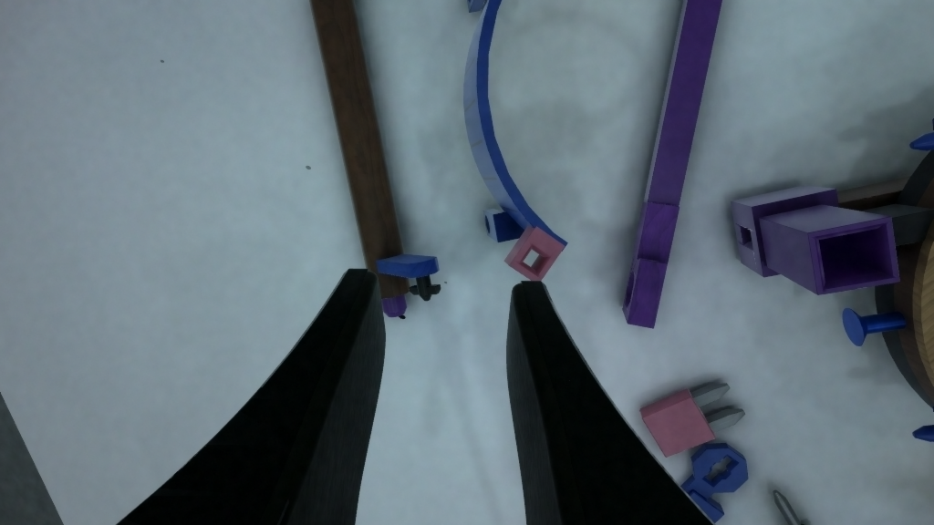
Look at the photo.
Horizontal alignment with the pink two-pronged block requires moving which way, left or right? -> right
How far forward must the end effector still travel before its fingertips draw even with the pink two-pronged block? -> roughly 86 mm
Give the distance from the end effector fingertips to the long brown bar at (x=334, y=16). -> roughly 240 mm
Is the robot's tool lined up with the blue panel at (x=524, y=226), allowing 50 mm of error? True or false? -> false
is the purple mast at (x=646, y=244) more right than the gripper fingers
True or false? -> true
What about the surface at (x=393, y=219), within 100 mm of the jaw tips? True or false? -> false
